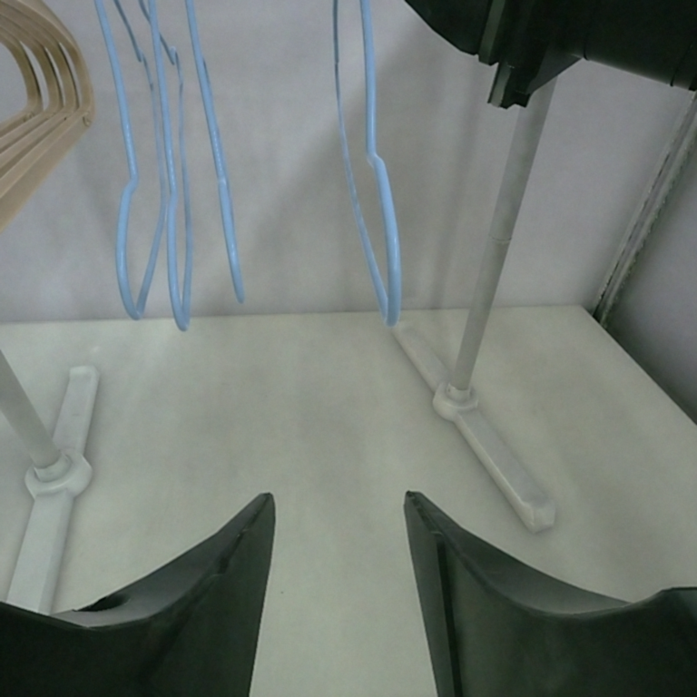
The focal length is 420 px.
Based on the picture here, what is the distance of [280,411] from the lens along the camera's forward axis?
0.58 meters

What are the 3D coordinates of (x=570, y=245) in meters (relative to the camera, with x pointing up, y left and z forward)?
(0.180, -0.387, 0.726)

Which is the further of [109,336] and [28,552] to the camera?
[109,336]

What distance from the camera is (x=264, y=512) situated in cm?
12.4

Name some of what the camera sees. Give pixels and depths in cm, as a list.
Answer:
- blue hanger (389, 226): 11.7 cm
- beige hanger (54, 148): 31.2 cm
- clothes rack (522, 497): 45.8 cm

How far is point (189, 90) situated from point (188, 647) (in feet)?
2.06

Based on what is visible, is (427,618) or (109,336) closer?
(427,618)

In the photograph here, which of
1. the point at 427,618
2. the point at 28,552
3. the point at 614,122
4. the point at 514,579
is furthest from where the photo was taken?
the point at 614,122

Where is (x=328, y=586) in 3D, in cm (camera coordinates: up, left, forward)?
(-23.0, 1.9, 40.2)

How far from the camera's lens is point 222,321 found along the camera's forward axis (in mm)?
739

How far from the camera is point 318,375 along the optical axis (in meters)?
0.64

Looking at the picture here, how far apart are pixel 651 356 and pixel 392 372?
1.469ft

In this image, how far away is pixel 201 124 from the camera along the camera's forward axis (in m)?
0.56

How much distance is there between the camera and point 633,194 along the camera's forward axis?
2.224 feet

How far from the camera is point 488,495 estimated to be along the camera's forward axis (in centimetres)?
48.3

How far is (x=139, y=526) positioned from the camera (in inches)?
17.45

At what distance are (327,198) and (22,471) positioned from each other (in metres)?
0.54

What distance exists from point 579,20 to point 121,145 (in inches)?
23.07
